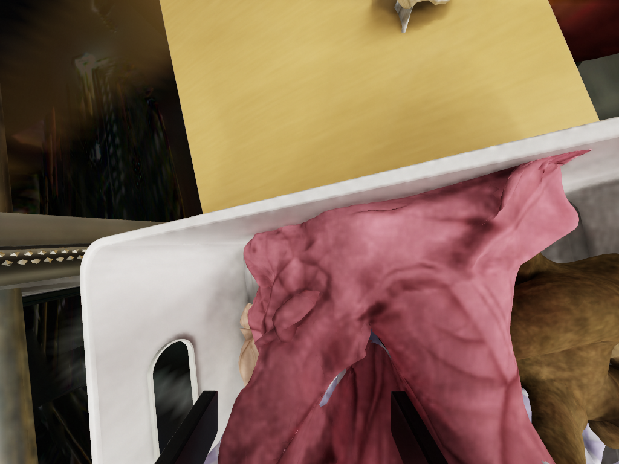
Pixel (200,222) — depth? 96 mm, roughly.
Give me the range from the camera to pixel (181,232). 111 mm or so.
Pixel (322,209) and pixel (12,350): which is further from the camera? Pixel (12,350) is the more distant one.
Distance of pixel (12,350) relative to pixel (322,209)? Looks like 293 mm.
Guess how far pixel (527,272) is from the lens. I'd say 111 mm.
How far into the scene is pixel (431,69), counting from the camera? The depth is 208 mm.
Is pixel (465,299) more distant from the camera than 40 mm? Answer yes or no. yes
